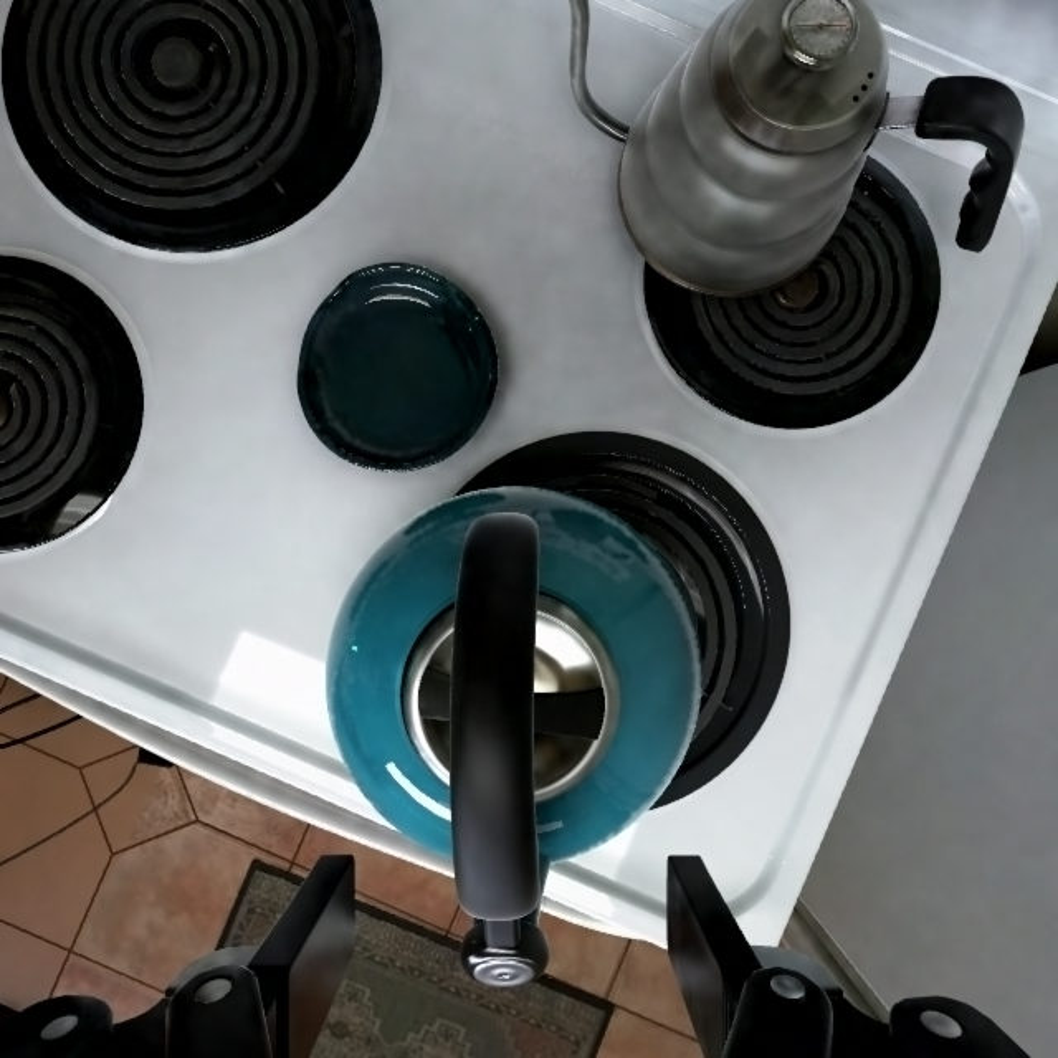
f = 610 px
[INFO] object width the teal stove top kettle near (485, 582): 17.4 centimeters
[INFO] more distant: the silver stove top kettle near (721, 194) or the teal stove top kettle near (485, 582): The silver stove top kettle
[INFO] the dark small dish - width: 12.6 centimeters
